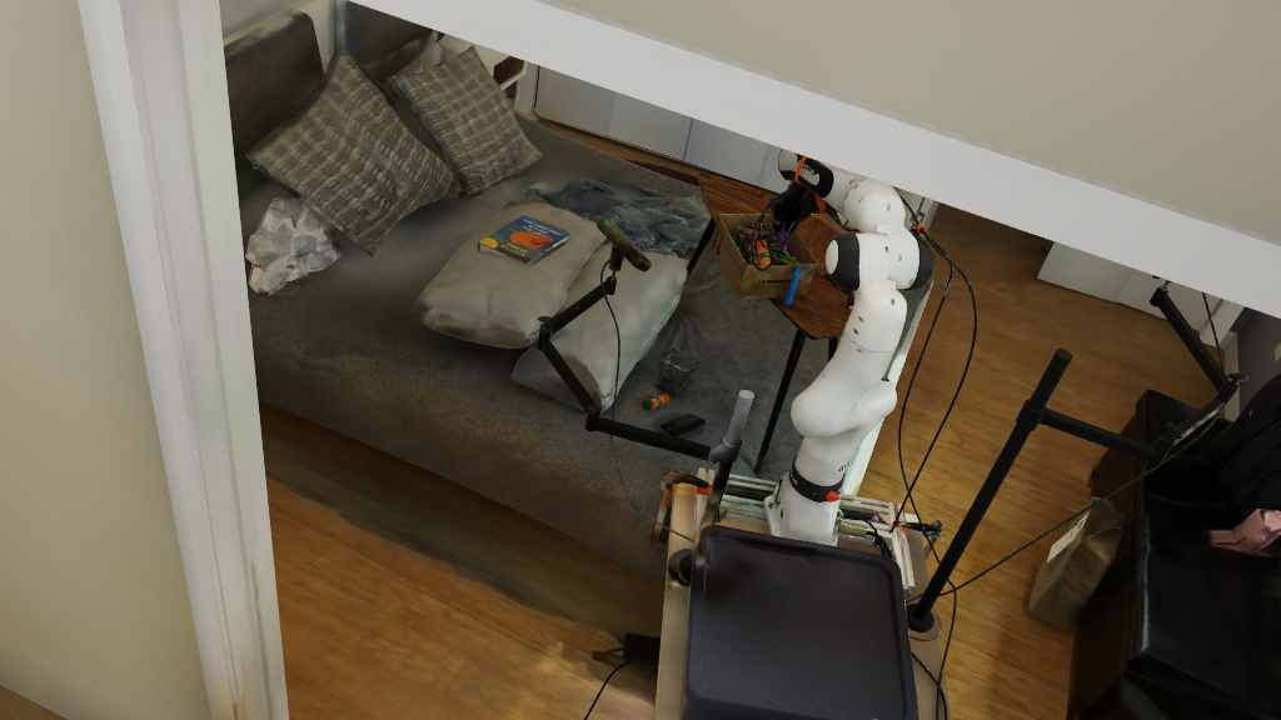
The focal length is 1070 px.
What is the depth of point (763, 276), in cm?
273.6
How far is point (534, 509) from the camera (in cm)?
301.5
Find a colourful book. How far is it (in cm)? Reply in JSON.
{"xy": [516, 245], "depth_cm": 311.5}
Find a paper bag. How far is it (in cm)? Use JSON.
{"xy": [1077, 554], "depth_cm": 322.8}
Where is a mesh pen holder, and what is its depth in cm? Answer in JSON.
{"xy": [674, 388], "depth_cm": 316.0}
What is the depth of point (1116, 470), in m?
3.660
